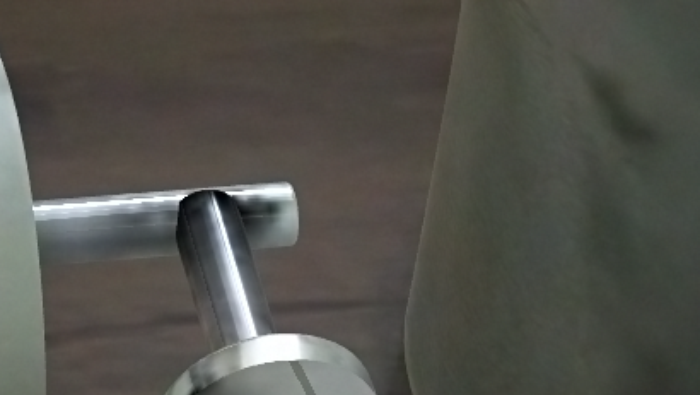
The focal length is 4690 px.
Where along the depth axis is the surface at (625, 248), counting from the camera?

About 160 cm

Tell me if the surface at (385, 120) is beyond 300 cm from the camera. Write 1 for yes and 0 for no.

0

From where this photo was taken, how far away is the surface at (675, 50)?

About 151 cm

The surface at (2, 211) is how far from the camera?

About 103 cm

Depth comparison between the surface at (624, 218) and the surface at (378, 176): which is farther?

The surface at (378, 176)

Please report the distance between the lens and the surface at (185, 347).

About 176 cm

